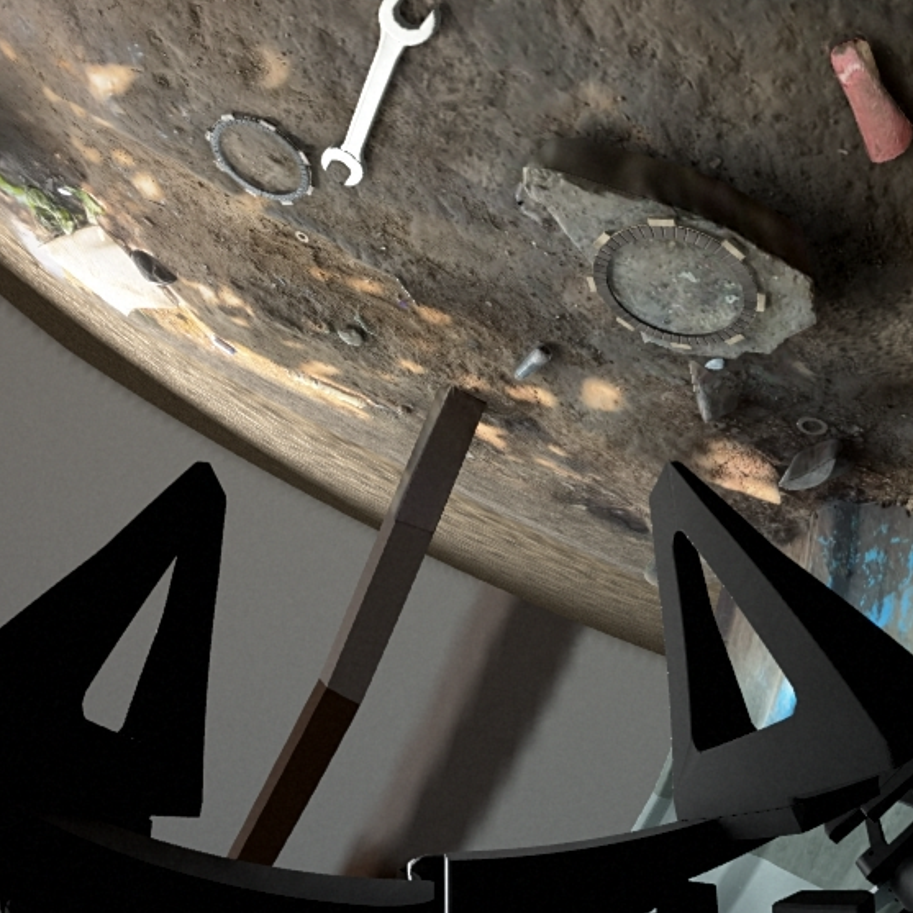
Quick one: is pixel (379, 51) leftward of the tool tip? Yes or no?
Yes
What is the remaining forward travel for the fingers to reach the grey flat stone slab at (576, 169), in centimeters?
22.4 cm
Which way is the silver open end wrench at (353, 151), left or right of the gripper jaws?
Left
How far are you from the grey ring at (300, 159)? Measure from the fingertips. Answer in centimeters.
39.8 cm
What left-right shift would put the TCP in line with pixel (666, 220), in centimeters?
13.0 cm to the right
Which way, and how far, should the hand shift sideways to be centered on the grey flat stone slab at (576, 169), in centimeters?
8.3 cm to the right
